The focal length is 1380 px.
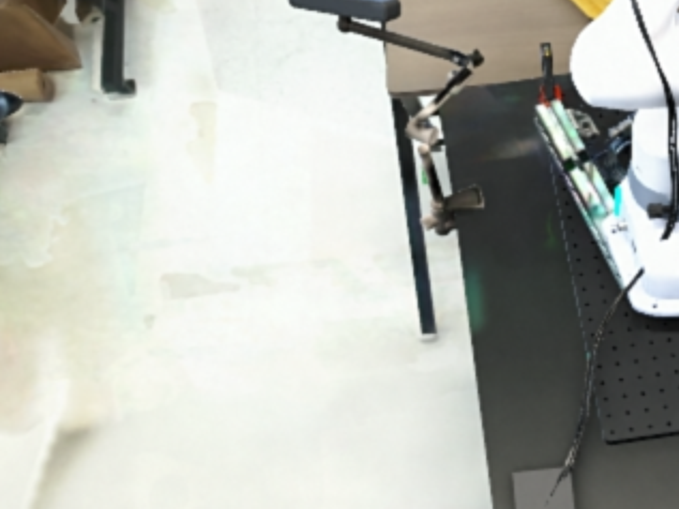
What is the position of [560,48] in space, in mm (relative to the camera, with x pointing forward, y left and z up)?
(2254, -360, 337)

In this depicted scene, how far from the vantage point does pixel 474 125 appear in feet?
6.934

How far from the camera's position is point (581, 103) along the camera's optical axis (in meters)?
2.085

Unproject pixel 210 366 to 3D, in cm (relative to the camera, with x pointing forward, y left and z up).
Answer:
(286.4, 26.3, -23.2)

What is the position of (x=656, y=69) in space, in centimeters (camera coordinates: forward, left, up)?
(157.2, -36.3, 21.3)

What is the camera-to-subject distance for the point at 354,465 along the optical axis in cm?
268.1

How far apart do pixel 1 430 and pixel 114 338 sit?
29.3 centimetres

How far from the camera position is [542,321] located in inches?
74.87

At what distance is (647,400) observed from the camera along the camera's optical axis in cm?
179.3

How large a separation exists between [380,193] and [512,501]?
1.360 meters

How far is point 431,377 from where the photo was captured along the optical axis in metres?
2.760

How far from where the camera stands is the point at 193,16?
342.7cm

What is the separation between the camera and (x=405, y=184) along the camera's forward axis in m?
2.682

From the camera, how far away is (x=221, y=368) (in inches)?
112.45

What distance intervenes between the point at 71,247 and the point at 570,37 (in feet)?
4.325
